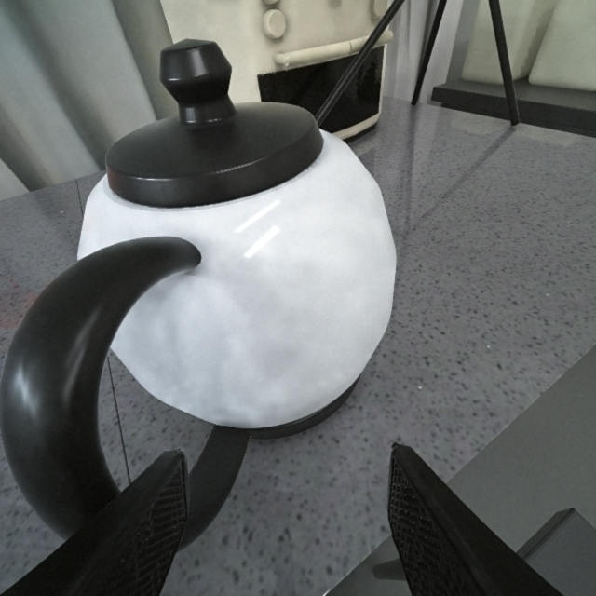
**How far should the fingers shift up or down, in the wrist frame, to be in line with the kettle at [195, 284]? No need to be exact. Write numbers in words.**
up five centimetres

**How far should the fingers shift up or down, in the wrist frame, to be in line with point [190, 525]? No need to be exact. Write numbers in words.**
down three centimetres

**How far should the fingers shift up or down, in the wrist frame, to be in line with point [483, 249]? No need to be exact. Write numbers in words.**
up five centimetres

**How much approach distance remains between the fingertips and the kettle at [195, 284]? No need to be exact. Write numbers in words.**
three centimetres

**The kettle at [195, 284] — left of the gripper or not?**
yes

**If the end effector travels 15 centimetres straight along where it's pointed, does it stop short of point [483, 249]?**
yes

